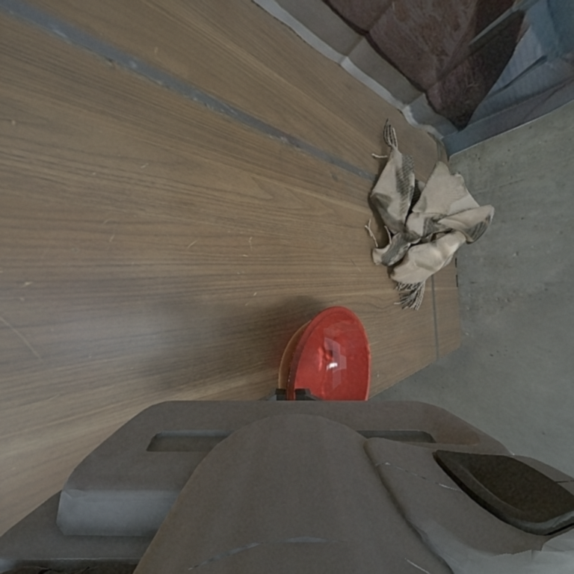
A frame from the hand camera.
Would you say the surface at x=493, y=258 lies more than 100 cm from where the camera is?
no

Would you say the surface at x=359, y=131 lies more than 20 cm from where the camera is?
yes

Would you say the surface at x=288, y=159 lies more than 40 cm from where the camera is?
no

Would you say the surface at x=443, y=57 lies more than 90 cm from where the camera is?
no

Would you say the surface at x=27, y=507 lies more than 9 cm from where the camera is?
yes

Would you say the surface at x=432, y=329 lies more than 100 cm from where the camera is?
no

